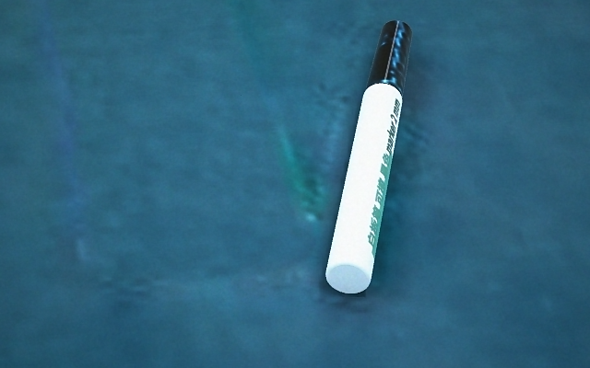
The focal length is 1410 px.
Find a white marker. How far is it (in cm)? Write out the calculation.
Location: (383, 113)
Edges: (344, 184), (386, 192)
Apparent size = sqrt((386 - 344)^2 + (192 - 184)^2) = 43 px
Actual size: about 1.5 cm
Depth = focal length * actual size / apparent size = 1410 * 1.5 / 43 = 49.2 cm
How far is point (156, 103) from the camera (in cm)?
56.3
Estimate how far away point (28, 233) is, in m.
0.51
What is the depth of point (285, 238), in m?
0.50
